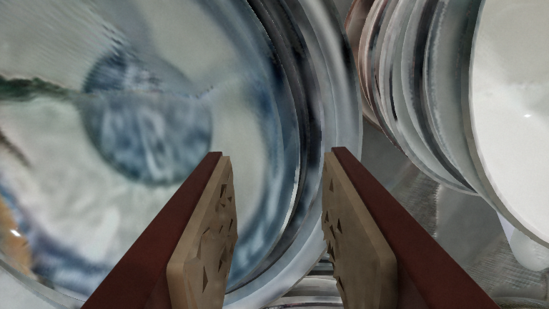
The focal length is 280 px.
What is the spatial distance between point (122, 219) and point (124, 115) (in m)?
0.059

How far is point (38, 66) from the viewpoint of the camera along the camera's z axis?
0.446 ft

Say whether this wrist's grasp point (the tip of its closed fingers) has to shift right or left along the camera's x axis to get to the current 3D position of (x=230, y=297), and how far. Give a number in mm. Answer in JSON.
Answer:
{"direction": "left", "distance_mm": 24}

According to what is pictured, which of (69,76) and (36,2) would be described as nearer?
(36,2)

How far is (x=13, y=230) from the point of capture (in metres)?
0.143

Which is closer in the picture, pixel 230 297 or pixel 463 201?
pixel 230 297

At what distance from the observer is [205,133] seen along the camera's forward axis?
0.498 feet

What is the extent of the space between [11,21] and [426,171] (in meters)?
0.192

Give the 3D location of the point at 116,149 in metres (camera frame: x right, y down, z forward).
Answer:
(-0.091, -0.003, 0.163)

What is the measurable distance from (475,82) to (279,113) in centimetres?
9.7

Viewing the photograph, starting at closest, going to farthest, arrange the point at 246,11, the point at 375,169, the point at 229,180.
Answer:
the point at 229,180 < the point at 246,11 < the point at 375,169

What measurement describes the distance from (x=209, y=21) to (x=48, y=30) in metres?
0.080

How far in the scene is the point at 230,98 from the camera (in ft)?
0.421

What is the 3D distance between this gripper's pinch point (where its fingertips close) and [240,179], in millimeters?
67

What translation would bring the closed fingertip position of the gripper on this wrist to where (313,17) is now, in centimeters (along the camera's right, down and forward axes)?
(1.3, -5.8, 2.6)

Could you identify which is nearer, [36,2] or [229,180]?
[229,180]

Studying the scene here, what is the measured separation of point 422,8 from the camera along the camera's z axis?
0.307ft

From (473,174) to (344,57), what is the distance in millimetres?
55

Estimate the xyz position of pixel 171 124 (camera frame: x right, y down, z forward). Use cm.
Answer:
(-5.6, -1.7, 15.4)

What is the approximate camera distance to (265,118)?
0.372 ft

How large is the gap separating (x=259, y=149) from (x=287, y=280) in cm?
6.4

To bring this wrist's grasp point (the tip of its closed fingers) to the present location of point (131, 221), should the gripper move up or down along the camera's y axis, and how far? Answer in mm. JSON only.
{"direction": "down", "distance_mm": 28}

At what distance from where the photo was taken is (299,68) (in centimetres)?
10.5

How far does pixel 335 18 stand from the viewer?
0.320ft

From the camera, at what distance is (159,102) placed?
150mm

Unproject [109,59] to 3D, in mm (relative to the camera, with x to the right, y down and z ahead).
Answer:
(-83, -48, 142)

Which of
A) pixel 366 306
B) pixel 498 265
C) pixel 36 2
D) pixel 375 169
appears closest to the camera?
pixel 366 306
